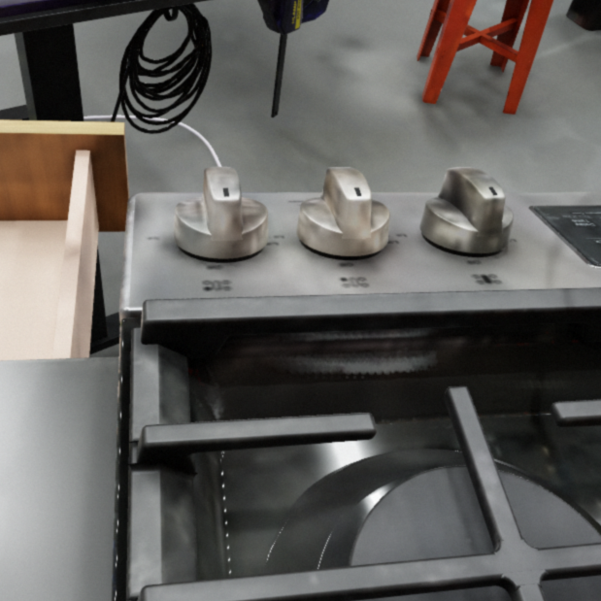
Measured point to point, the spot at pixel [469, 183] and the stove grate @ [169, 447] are 223 millimetres apart.
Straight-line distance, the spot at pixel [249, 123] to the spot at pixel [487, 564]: 1933 millimetres.
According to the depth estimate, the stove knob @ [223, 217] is 352 millimetres from the camera.
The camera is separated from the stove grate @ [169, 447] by 256 millimetres.
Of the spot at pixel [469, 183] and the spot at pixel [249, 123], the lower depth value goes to the spot at pixel [469, 183].
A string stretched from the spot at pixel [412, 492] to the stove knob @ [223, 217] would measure 159 millimetres.
